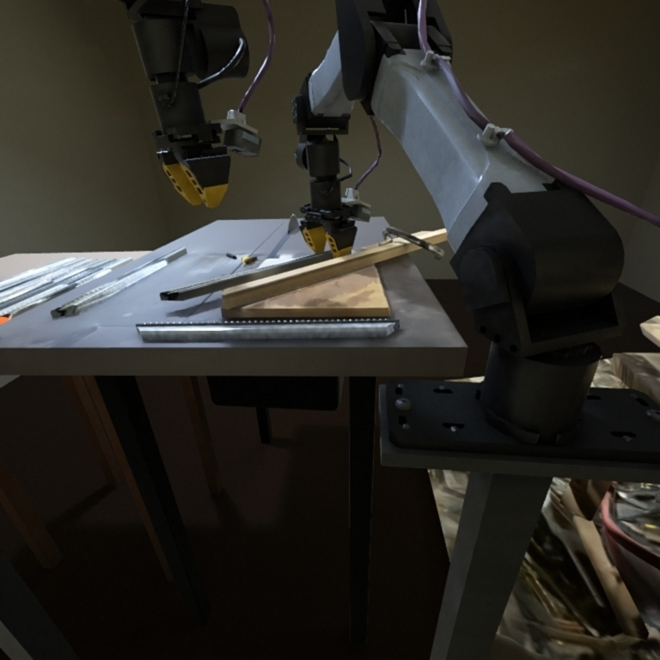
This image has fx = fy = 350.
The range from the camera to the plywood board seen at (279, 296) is 51.1 cm.
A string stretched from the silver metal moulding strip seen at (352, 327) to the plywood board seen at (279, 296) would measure 14.5 cm.
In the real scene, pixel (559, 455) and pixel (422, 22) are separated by 36.9 cm, point to point.
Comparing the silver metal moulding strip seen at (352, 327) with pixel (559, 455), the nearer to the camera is pixel (559, 455).
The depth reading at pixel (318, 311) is 47.3 cm.
